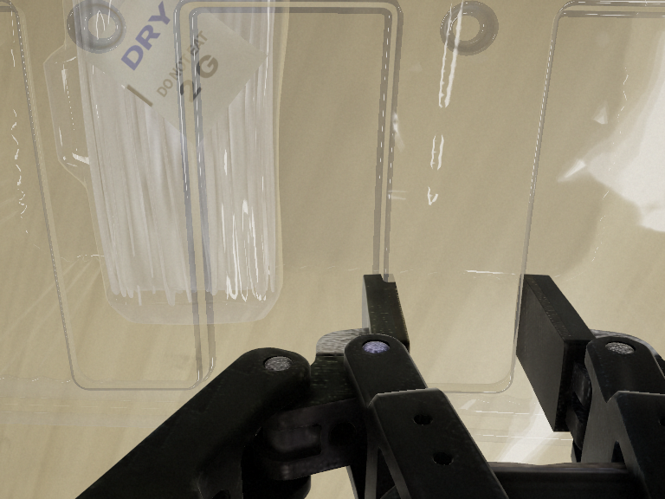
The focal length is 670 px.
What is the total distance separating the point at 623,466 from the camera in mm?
98

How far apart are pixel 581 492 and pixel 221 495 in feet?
0.17

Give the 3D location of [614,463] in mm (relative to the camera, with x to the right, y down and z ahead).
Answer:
(42, 32, 99)

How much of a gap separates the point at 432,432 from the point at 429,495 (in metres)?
0.01

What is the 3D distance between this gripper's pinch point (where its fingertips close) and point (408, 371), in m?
0.06

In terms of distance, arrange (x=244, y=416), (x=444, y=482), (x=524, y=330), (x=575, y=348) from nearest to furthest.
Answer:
(x=444, y=482)
(x=244, y=416)
(x=575, y=348)
(x=524, y=330)

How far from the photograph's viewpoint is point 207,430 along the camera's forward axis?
0.332 ft

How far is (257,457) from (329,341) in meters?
0.03

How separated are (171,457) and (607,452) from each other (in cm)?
6.7

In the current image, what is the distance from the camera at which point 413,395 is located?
10.1 centimetres

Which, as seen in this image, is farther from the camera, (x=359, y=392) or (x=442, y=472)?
(x=359, y=392)

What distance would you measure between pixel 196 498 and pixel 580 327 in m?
0.09

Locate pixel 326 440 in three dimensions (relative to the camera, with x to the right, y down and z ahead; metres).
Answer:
(-0.001, 0.035, 0.121)

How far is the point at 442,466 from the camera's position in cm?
8.6

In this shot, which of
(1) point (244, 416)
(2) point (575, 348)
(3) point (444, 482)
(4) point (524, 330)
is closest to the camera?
(3) point (444, 482)

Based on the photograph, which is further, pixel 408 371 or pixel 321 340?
pixel 321 340

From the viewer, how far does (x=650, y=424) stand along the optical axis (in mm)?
95

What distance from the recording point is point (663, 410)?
3.87 inches

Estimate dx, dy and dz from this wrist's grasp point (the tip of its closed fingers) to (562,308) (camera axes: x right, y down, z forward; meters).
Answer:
(0.020, -0.003, -0.024)

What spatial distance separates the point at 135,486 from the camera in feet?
0.29

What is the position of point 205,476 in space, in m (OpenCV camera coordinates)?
(-0.018, 0.032, 0.095)

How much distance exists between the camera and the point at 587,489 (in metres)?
0.09

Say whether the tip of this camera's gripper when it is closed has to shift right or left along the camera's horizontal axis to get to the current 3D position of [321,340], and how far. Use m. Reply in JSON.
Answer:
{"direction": "left", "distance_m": 0.034}

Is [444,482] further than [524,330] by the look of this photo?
No

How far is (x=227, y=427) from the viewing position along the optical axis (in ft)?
0.34
